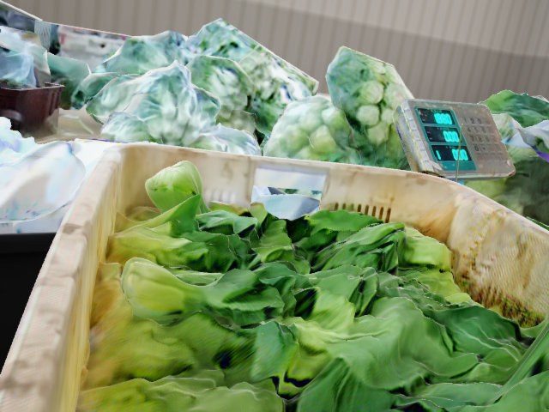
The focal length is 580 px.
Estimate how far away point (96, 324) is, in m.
0.460
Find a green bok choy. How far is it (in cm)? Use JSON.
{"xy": [165, 305], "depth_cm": 46.9}
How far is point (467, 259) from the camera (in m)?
0.712
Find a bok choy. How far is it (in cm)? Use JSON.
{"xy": [347, 220], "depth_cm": 74.4}
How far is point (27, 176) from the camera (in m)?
0.694
